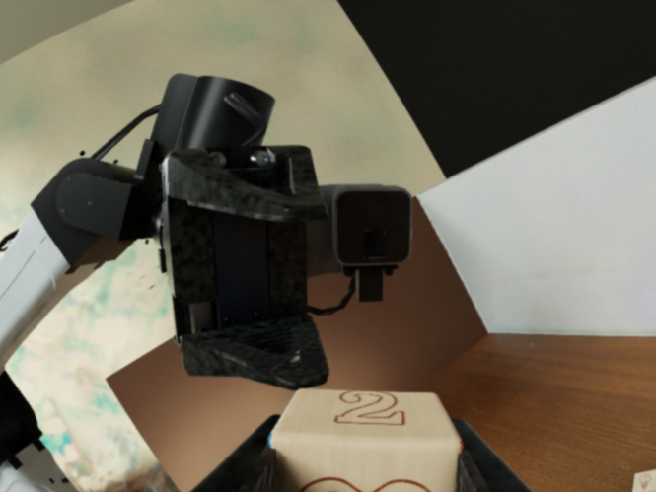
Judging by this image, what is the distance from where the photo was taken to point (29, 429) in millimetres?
351

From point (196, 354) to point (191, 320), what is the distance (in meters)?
0.028

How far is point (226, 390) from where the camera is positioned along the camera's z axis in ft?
2.884

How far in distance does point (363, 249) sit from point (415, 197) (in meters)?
0.859

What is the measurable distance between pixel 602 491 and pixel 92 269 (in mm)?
556

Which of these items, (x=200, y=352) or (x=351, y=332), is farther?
(x=351, y=332)

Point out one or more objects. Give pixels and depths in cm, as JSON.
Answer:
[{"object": "alphabet block", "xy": [380, 450], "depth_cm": 6.5}]

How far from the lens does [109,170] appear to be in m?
0.284

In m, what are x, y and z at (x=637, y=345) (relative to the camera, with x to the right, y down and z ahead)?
(0.502, 0.154, 0.645)

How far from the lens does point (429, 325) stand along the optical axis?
3.421 ft

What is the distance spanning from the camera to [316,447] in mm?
66

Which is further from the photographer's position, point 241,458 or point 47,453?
point 47,453

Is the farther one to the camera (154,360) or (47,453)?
(154,360)

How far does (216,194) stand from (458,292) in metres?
0.980

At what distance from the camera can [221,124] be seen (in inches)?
11.21

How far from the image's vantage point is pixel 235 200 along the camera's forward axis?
0.547 ft

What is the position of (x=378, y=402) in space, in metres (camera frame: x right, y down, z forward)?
(0.009, 0.029, 0.086)

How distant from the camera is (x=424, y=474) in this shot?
2.54 inches
